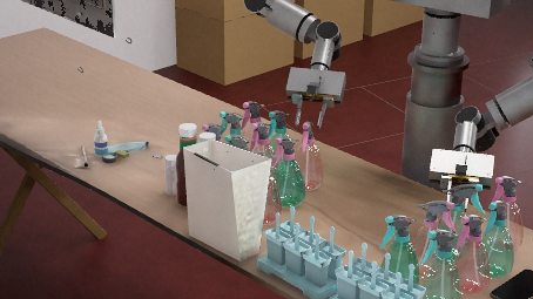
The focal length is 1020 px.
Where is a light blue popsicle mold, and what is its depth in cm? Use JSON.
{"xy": [309, 291], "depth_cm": 221.7}
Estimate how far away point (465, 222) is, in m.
2.155
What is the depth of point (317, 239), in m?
2.191
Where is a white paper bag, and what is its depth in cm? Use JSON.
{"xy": [227, 221], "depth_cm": 232.9}
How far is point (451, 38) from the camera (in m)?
2.703
